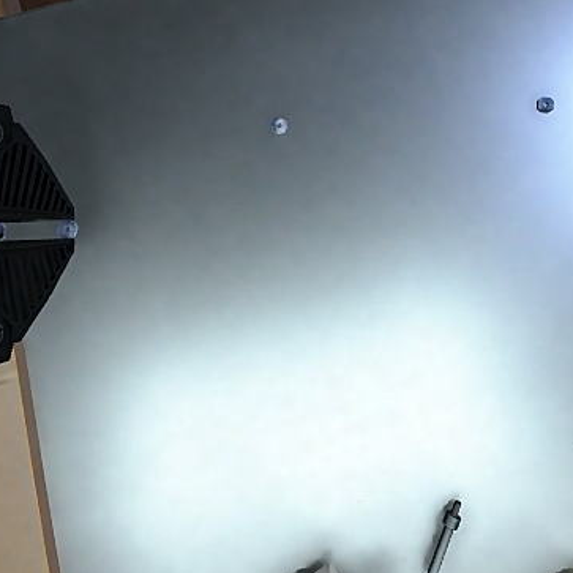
**Question:** I want to know how far the spot at <49, 447> is from the camera.
(A) 815 millimetres
(B) 452 millimetres
(C) 1471 millimetres
(D) 250 millimetres
**Answer:** (D)

**Question:** What's the depth of the spot at <232, 520> in this frame?
(A) 251 millimetres
(B) 398 millimetres
(C) 158 millimetres
(D) 630 millimetres
**Answer:** (A)

**Question:** Ranking the spot at <16, 247> and the spot at <314, 67> by distance from the camera, which comes out farther?
(A) the spot at <16, 247>
(B) the spot at <314, 67>
**Answer:** (B)

**Question:** What is the distance between the spot at <49, 447> and the spot at <531, 48>, measured point to point?
(A) 243 millimetres
(B) 352 millimetres
**Answer:** (A)

**Question:** Depth reading at the spot at <49, 142>?
(A) 238 millimetres
(B) 372 millimetres
(C) 97 millimetres
(D) 152 millimetres
**Answer:** (A)

